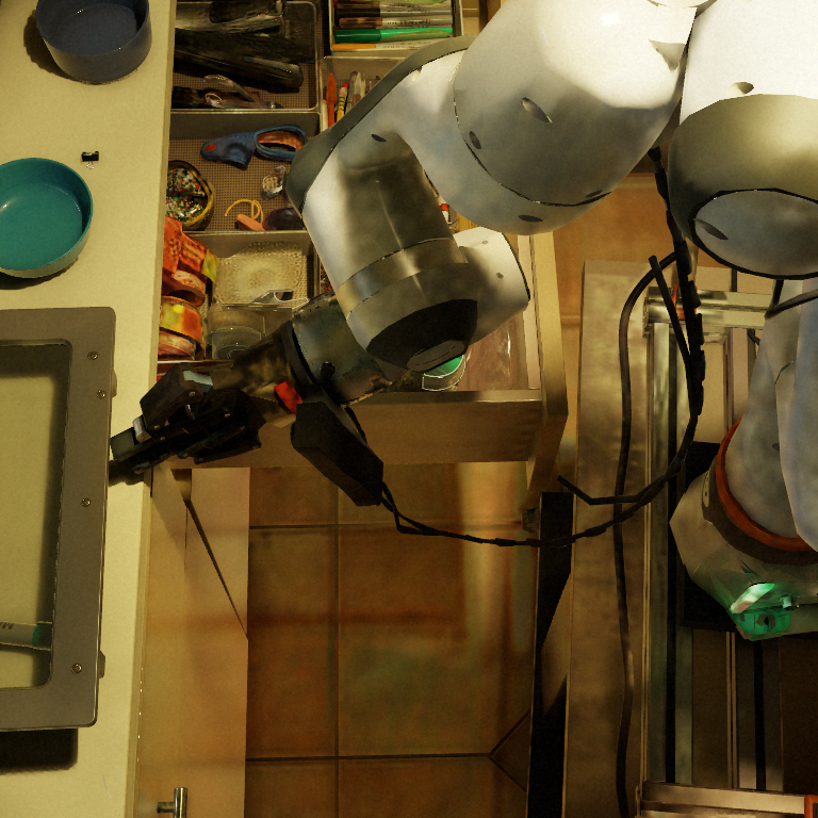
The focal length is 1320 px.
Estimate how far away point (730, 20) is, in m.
0.591
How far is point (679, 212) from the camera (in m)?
0.601
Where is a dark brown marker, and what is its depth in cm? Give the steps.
Position in the image: (375, 13)
Endpoints: (335, 13), (451, 11)
Span in the image = √((451 - 335)² + (13 - 11)²) = 116 px
True span ≈ 13.4 cm
Depth = focal length × true span / span in the image = 1320 × 13.4 / 116 = 152.5 cm
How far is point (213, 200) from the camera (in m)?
1.433
